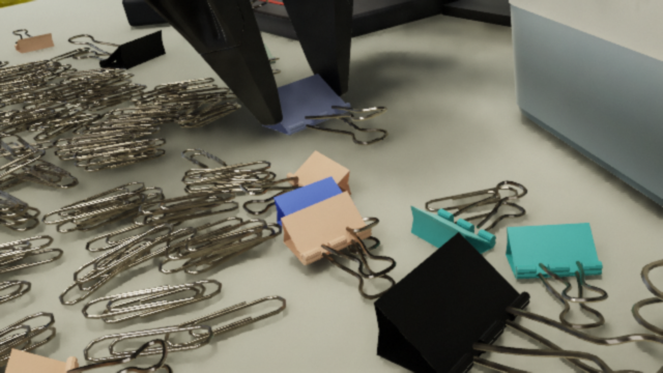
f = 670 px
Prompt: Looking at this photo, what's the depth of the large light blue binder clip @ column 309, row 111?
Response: about 0.266 metres

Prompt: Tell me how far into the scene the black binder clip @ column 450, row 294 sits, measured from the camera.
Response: about 0.144 metres

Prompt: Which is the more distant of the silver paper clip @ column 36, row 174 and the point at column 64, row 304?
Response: the silver paper clip @ column 36, row 174

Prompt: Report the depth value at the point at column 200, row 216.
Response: about 0.197 metres

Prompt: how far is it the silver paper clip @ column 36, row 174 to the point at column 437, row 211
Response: about 0.137 metres

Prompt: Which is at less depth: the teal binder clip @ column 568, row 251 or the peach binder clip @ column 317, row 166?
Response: the teal binder clip

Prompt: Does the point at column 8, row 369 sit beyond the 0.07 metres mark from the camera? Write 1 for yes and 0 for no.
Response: 1

